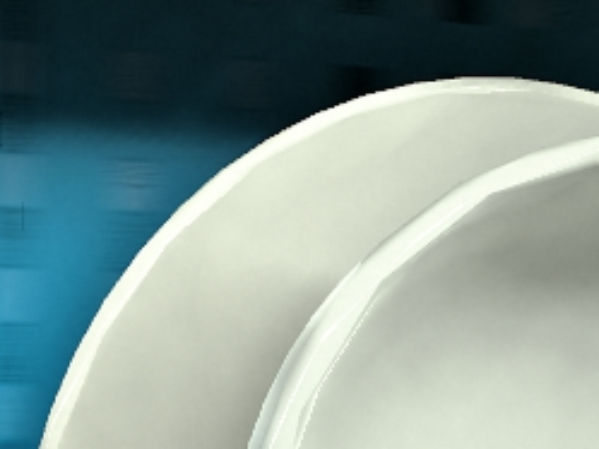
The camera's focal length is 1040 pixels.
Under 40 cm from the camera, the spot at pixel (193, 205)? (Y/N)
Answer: Y.
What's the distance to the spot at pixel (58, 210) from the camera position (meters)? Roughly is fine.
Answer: Looks like 0.17 m.
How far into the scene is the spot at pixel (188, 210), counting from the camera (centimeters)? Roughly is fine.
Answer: It's 15 cm away.
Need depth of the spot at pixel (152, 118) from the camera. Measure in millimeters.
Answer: Somewhere near 175 mm.
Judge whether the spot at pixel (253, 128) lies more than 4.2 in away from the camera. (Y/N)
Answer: Y.
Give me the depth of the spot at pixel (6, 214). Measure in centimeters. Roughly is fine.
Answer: The depth is 17 cm.
